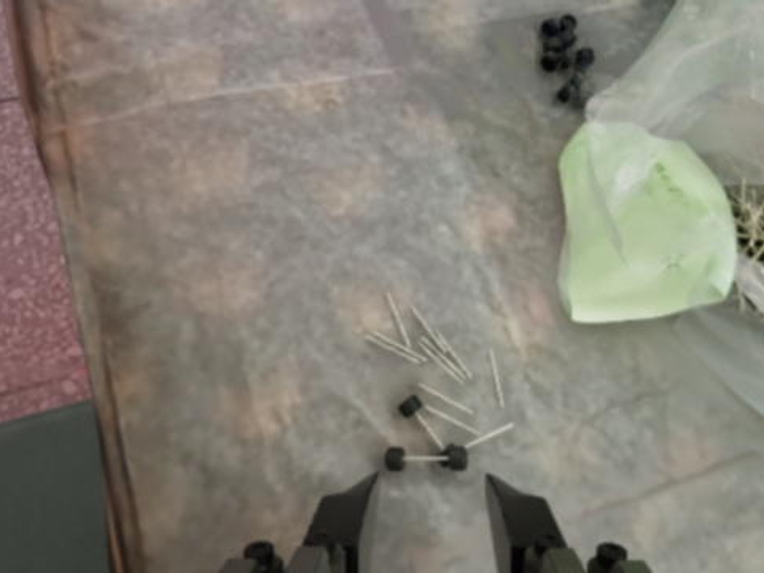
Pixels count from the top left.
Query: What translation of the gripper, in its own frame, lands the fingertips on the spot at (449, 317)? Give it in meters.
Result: right by 0.01 meters, up by 0.05 meters and forward by 0.05 meters
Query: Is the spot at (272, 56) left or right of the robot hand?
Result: left
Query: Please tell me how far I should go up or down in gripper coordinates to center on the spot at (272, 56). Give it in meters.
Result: up by 0.16 meters
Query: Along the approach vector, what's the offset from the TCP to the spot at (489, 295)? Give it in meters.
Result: 0.06 meters
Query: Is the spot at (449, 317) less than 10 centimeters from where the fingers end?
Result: yes
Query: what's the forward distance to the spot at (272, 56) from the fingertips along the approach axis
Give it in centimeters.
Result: 8 centimeters
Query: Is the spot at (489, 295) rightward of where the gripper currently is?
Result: yes
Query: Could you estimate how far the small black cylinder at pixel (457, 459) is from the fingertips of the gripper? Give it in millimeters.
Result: 17 millimeters
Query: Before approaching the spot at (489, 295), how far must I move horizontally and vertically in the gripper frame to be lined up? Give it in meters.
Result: right by 0.02 meters and up by 0.06 meters
